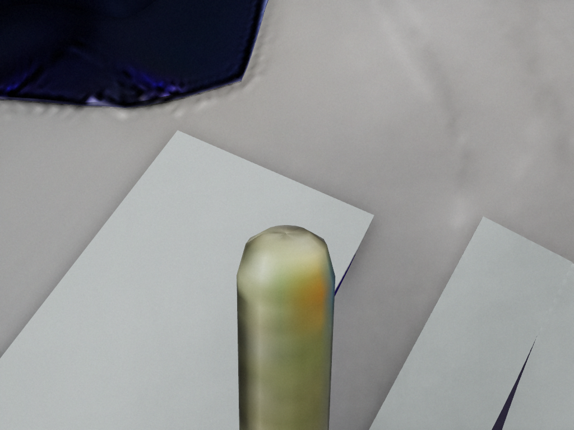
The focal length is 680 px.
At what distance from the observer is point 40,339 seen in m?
0.248

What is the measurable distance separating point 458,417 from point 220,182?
0.133m

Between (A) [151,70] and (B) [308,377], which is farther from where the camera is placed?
(A) [151,70]

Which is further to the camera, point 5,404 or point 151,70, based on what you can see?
point 151,70

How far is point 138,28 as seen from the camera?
1.090 ft

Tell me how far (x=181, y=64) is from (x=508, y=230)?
16.9 cm

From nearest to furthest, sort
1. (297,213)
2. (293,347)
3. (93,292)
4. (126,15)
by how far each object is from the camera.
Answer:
(293,347) < (93,292) < (297,213) < (126,15)

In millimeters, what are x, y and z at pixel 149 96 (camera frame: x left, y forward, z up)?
(64, 314, 55)

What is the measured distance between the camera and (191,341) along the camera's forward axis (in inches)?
9.90

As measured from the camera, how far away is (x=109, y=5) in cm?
32.9

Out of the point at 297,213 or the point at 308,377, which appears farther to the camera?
the point at 297,213

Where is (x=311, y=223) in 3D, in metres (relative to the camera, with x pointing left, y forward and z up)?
(-0.010, 0.281, -0.003)

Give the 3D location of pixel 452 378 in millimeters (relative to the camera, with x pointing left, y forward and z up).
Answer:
(-63, 258, -62)

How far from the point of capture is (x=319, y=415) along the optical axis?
8.3cm

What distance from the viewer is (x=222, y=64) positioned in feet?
1.076

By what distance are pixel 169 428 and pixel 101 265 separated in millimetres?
69

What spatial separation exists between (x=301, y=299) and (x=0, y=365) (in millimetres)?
202

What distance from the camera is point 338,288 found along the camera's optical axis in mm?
270

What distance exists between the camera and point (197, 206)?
0.922ft

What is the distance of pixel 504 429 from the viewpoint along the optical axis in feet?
0.821

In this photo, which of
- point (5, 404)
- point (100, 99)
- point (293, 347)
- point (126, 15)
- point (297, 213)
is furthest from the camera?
point (126, 15)

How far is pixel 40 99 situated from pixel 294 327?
0.887 ft
